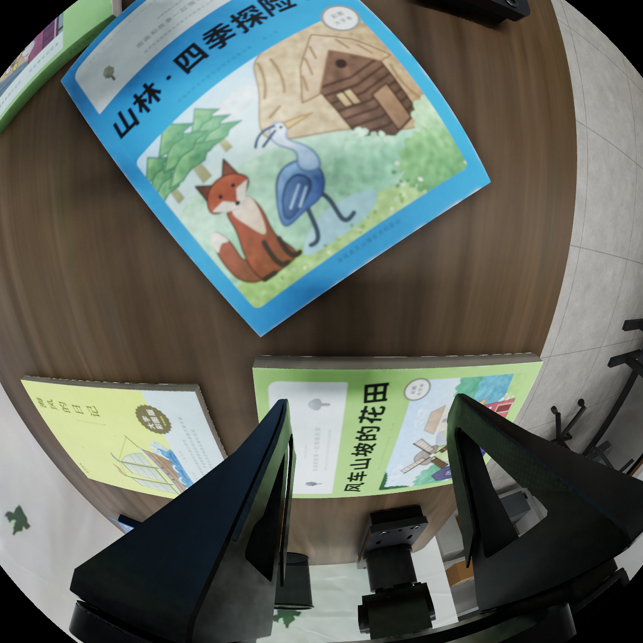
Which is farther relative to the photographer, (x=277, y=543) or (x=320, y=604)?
(x=320, y=604)

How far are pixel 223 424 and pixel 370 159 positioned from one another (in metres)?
0.199

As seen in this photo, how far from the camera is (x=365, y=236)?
0.416ft

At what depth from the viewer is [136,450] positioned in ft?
0.649

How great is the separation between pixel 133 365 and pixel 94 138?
0.514 ft

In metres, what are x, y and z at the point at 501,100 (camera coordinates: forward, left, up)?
(0.102, -0.106, 0.130)

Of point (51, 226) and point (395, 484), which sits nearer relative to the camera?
point (51, 226)

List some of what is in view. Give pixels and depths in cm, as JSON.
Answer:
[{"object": "yellow book", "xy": [133, 454], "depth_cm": 20.0}, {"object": "blue book", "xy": [324, 89], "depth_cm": 9.5}]

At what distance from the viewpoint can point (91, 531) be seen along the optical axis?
0.266 metres

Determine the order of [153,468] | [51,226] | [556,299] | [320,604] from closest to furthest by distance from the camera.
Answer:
1. [51,226]
2. [556,299]
3. [153,468]
4. [320,604]

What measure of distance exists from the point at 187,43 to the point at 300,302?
152mm

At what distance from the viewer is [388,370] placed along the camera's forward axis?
0.525 feet

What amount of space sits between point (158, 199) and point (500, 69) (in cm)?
21.0

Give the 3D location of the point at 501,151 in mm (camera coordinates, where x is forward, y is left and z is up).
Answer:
(117, -105, 99)

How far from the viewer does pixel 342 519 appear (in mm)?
276

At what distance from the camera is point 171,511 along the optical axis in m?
0.035

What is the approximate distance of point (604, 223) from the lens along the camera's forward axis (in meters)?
0.818

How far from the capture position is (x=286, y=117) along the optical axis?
100 millimetres
